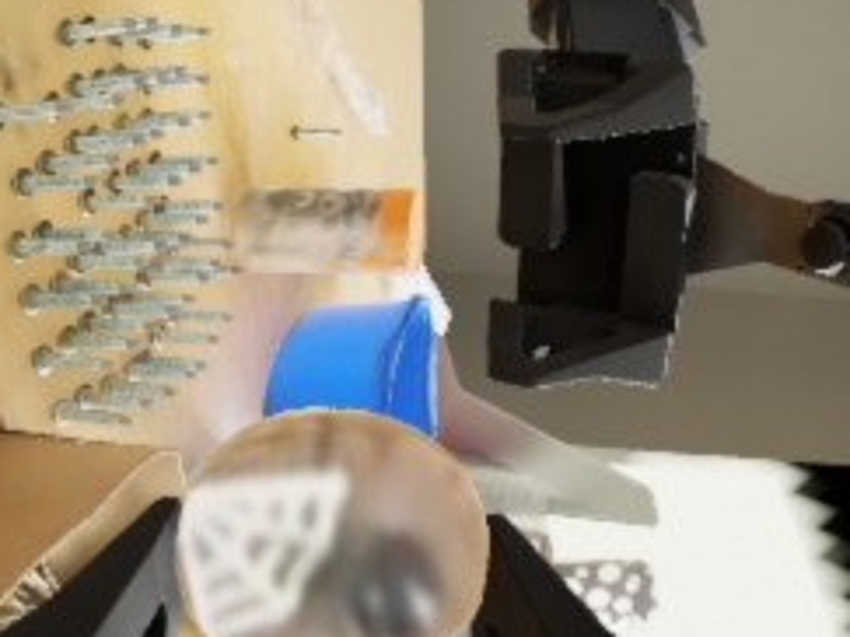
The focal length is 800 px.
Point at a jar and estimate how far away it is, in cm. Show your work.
Pixel: (299, 232)
Edge pixels: (231, 232), (373, 232)
Apparent span = 373 − 231 = 142 px
Real span ≈ 9.7 cm
Distance = focal length × real span / apparent span = 800 × 9.7 / 142 = 54.6 cm
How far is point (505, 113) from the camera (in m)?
0.203
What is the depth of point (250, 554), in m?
0.102
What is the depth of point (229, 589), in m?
0.104
